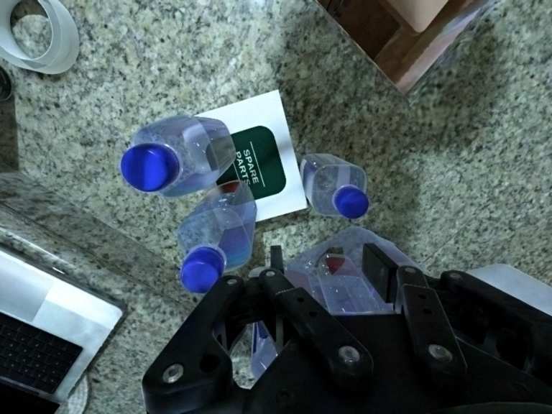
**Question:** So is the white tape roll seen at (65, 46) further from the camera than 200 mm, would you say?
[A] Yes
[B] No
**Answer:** A

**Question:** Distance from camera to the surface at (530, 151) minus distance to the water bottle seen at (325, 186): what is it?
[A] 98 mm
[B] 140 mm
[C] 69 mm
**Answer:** B

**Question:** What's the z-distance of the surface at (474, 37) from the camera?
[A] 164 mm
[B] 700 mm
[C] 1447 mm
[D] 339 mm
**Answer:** D

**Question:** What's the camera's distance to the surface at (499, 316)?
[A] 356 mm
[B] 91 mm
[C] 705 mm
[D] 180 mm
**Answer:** B

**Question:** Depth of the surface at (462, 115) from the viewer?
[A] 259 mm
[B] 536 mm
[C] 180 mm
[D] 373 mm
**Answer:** D

